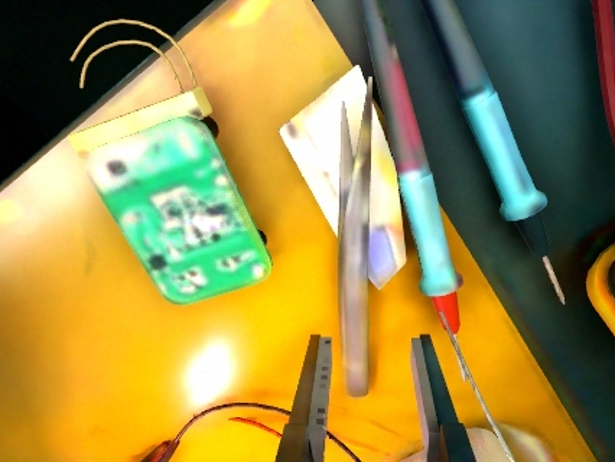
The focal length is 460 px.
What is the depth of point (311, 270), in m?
0.18
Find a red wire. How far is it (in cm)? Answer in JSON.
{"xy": [602, 9], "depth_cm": 14.1}
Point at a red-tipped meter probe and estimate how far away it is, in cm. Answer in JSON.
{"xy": [432, 282], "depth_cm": 16.7}
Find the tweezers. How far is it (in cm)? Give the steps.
Pixel: (357, 215)
Edge pixels: (337, 237), (369, 237)
Span in pixels = 369 − 337 = 32 px
True span ≈ 1.2 cm
Distance = focal length × true span ÷ span in pixels = 460 × 1.2 ÷ 32 = 17.2 cm
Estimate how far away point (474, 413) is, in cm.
21.1
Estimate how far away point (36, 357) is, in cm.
20.0
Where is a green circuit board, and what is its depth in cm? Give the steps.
Pixel: (165, 182)
Edge pixels: (98, 194), (217, 134)
Span in pixels = √((217 − 98)² + (194 − 134)²) = 133 px
True span ≈ 4.2 cm
Distance = focal length × true span ÷ span in pixels = 460 × 4.2 ÷ 133 = 14.5 cm
